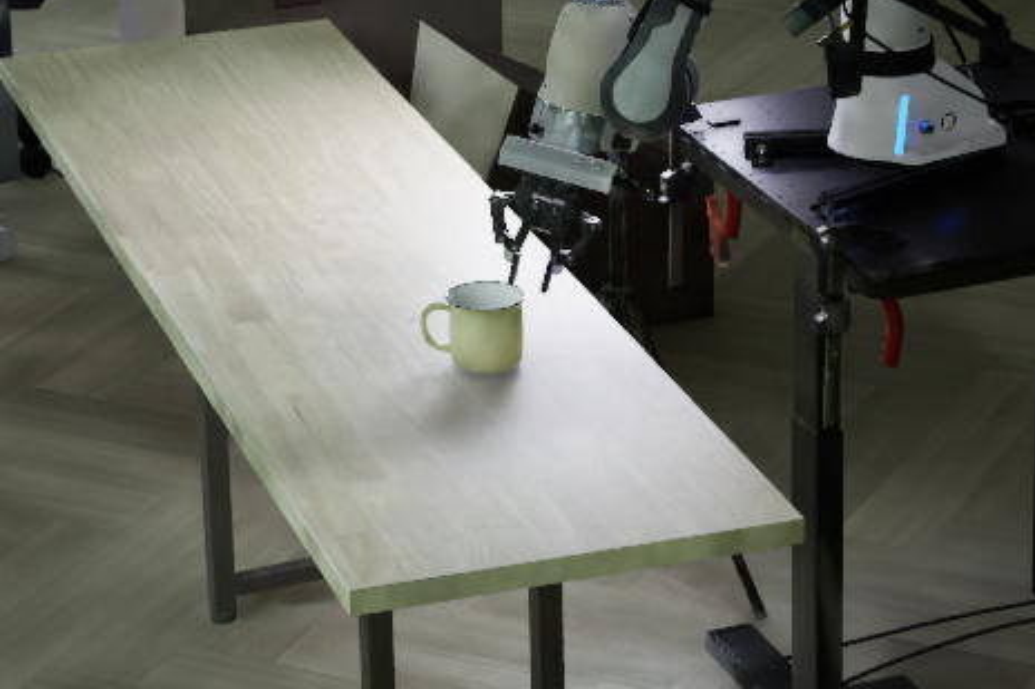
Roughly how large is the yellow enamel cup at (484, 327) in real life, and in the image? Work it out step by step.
Real span ≈ 12.4 cm
Edges: (422, 327), (524, 327)
Apparent span = 524 - 422 = 102 px
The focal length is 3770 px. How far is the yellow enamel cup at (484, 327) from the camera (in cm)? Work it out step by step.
Distance from the camera = focal length * real span / apparent span = 3770 * 12.4 / 102 = 458.3 cm
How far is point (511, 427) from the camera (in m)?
4.320
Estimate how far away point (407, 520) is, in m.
4.087
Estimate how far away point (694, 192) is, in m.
6.386
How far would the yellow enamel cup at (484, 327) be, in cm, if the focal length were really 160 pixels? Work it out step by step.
Distance from the camera = focal length * real span / apparent span = 160 * 12.4 / 102 = 19.5 cm
